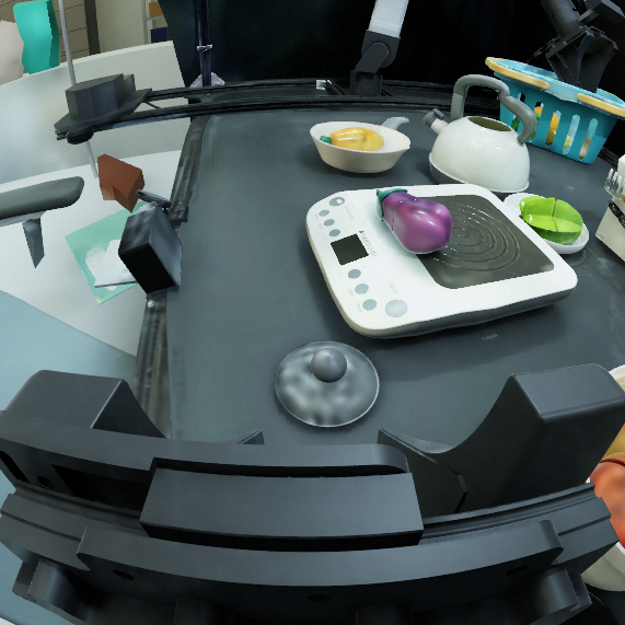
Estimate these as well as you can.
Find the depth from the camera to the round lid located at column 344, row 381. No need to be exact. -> I'd say 20 centimeters.
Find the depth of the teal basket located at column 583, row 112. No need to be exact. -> I'd say 43 centimeters.
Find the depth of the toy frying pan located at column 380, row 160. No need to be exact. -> I'd say 38 centimeters.
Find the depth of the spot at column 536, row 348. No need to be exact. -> I'd say 23 centimeters.
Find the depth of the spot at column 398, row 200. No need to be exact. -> I'd say 25 centimeters.
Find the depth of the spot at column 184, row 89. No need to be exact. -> I'd say 68 centimeters.
